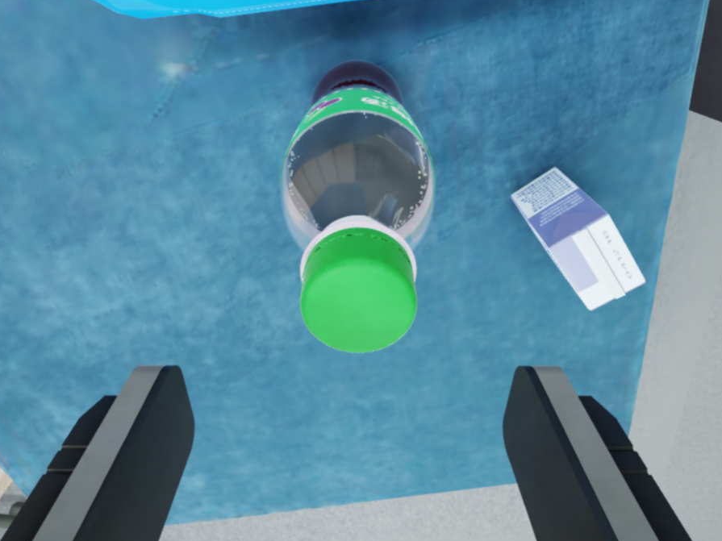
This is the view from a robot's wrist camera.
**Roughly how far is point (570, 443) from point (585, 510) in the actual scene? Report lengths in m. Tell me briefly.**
Roughly 0.010 metres.

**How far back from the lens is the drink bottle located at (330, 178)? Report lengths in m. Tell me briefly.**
Maybe 0.145 metres.

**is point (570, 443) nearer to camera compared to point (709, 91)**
Yes.

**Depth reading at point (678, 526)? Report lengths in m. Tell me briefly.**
0.064 metres or so.

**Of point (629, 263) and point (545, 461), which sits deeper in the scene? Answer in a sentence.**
Point (629, 263) is farther.

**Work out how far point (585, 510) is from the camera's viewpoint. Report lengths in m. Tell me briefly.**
0.063 metres, roughly.

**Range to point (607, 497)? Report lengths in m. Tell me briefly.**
Depth: 0.063 metres.

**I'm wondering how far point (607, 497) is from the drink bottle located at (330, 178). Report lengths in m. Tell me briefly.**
Around 0.110 metres.

